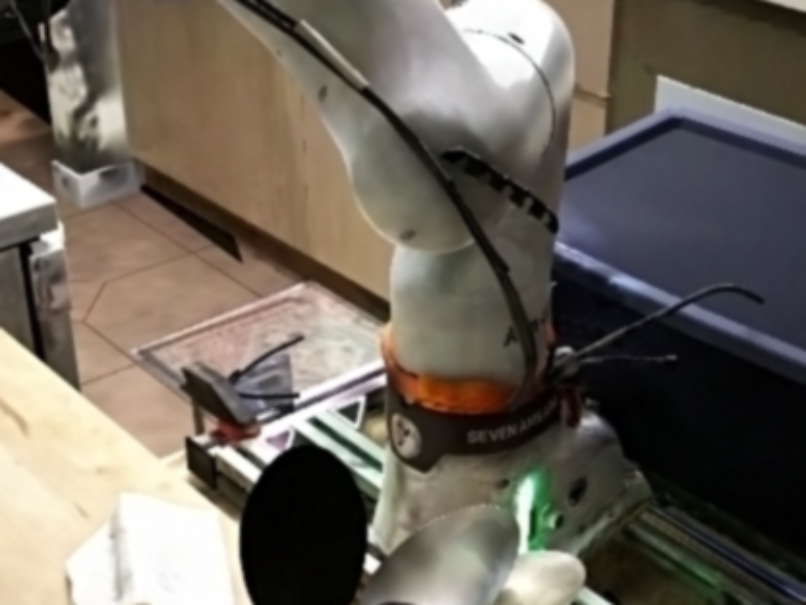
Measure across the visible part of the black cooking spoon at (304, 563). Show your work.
Physical size ≈ 6.2 cm
Edge pixels: (240, 563), (364, 563)
Size in the image = 364 - 240 = 124 px
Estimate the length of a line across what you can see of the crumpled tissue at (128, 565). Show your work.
Physical size ≈ 11.6 cm
Edge pixels: (69, 577), (224, 546)
Size in the image = √((224 - 69)² + (577 - 546)²) = 158 px
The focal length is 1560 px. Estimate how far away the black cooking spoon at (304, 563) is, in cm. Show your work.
Depth = focal length × physical size / size in the image = 1560 × 6.2 / 124 = 78.0 cm
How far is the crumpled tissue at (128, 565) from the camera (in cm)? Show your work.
Depth = focal length × physical size / size in the image = 1560 × 11.6 / 158 = 114.5 cm
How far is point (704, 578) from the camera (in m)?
1.206
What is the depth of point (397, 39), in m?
0.928
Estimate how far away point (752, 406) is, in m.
1.197
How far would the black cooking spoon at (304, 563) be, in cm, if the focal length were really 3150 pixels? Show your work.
Depth = focal length × physical size / size in the image = 3150 × 6.2 / 124 = 157.5 cm
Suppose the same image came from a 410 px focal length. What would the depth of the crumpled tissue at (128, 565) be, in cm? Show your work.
Depth = focal length × physical size / size in the image = 410 × 11.6 / 158 = 30.1 cm
